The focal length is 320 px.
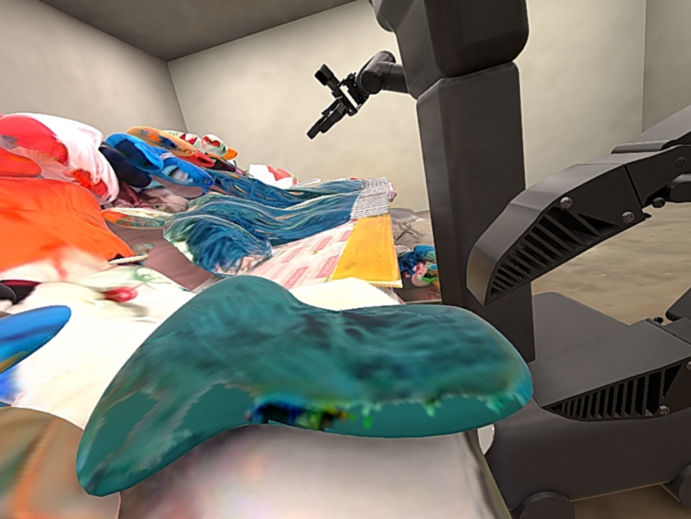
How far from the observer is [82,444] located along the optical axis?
9.5cm

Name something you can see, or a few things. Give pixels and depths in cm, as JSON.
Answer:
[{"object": "pale pink yarn", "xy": [70, 141], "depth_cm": 40.7}, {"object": "bright blue yarn skein", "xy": [130, 146], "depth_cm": 56.0}, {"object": "large dark green hank", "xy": [250, 352], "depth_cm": 13.7}, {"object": "blue threads", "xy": [229, 250], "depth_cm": 42.3}]

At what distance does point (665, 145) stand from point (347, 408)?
136mm

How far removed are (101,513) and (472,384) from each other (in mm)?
117

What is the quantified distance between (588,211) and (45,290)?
0.41m

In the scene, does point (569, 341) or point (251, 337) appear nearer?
point (251, 337)

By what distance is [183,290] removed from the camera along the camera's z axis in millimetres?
366

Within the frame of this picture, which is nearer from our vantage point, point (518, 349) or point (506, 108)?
point (506, 108)

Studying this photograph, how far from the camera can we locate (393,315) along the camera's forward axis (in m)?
0.18

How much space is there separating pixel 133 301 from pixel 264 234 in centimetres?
24.6

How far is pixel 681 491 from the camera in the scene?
0.57 meters

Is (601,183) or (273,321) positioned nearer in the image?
(601,183)

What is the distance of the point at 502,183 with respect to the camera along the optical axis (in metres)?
0.58

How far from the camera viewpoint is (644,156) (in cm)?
11.3

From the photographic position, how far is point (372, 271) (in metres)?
0.31

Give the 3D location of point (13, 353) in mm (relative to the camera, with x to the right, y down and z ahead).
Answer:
(-139, 39, 126)

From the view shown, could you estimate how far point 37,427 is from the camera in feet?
0.35

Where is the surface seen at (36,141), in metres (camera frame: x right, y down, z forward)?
(-0.367, -0.139, 0.360)
